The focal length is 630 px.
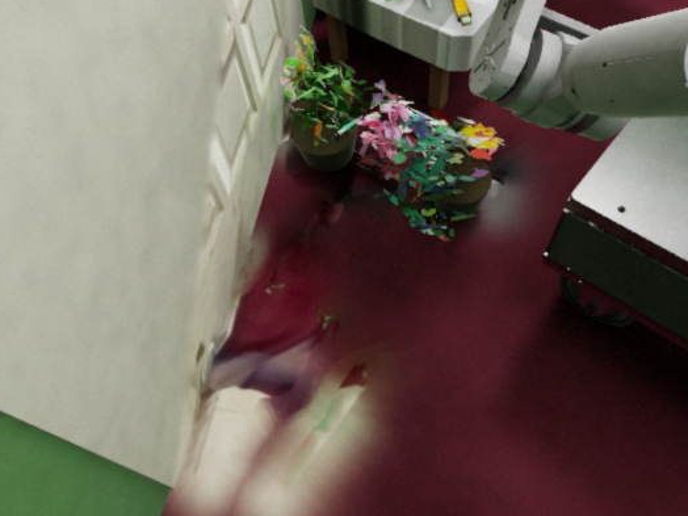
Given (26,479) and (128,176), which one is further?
(128,176)

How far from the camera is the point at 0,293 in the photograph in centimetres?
56.9

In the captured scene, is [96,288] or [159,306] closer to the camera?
[96,288]

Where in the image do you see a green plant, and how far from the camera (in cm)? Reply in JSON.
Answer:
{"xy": [318, 147], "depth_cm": 129.6}

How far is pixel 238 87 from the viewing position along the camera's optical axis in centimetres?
110.2

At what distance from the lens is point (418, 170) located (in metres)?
1.10

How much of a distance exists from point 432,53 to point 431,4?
0.09 metres

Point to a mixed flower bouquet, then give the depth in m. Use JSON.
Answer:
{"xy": [464, 189], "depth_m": 1.224}

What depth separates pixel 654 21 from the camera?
1.489ft

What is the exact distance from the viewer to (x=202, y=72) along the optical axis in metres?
0.94

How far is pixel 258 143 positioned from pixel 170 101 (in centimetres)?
41.1

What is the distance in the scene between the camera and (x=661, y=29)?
43.8cm

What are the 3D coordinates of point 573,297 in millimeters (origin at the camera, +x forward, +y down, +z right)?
(1159, 70, 407)

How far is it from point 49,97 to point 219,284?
598mm

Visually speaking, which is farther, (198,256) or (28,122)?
(198,256)

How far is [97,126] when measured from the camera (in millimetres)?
688

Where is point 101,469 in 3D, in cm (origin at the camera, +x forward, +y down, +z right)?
(82.7, 28.4, -32.6)

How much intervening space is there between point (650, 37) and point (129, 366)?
0.71 metres

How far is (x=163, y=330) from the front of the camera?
939 mm
